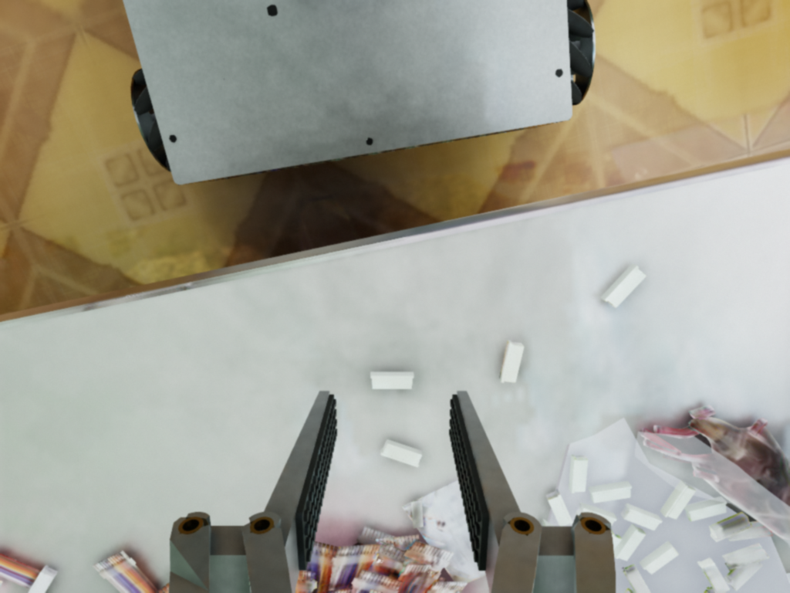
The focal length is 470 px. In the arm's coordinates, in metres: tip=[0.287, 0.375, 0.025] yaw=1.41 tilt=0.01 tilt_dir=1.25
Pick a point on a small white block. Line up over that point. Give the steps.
Small white block: at (616, 488)
Where the gripper would land: (392, 370)
Offset right in the image ≈ 0.126 m
Offset up in the image ≈ -0.072 m
Image right, in the arm's axes = (cos(yaw), sin(yaw)) = (cos(1.41), sin(1.41)) = (0.160, 0.987)
Image up, in the arm's axes = (-sin(yaw), cos(yaw)) = (-0.987, 0.160)
Move = offset right × image right + offset up × image up = 0.126 × (0.160, 0.987) + (-0.072) × (-0.987, 0.160) = (0.091, 0.113) m
New position = tip + move = (0.287, 0.375) + (0.091, 0.113) = (0.378, 0.488) m
Distance to move = √(0.091² + 0.113²) = 0.145 m
Lined up before the move (within 0.02 m)? 0.145 ≥ 0.02, so no
